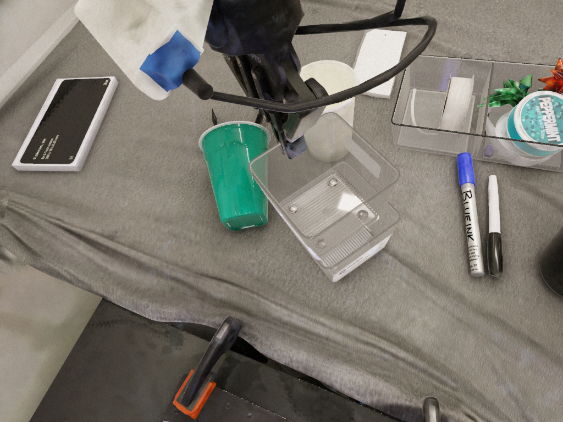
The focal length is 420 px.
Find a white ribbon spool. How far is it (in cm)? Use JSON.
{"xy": [451, 107], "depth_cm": 51.1}
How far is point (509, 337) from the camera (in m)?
0.433
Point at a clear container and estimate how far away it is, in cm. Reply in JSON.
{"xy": [373, 177], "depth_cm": 39.2}
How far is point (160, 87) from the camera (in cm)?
21.7
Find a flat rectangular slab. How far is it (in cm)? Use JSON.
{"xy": [75, 109], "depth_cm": 71.2}
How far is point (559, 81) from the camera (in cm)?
50.9
